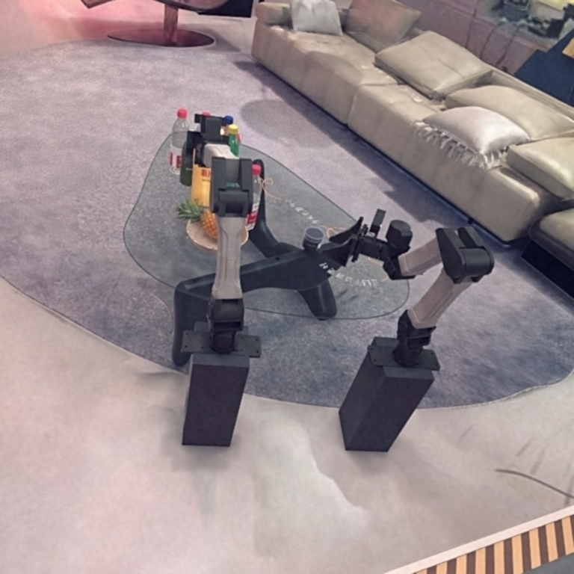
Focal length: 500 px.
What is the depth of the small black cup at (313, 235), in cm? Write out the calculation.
Physical span ≈ 8.7 cm
Endpoints: (308, 250), (317, 226)
Apparent span = sqrt((317 - 308)^2 + (250 - 226)^2) = 26 px
Distance = focal length * physical span / apparent span = 500 * 8.7 / 26 = 167.3 cm
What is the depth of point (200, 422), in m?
1.388
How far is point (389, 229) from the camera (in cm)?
135.7
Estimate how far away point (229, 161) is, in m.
1.144
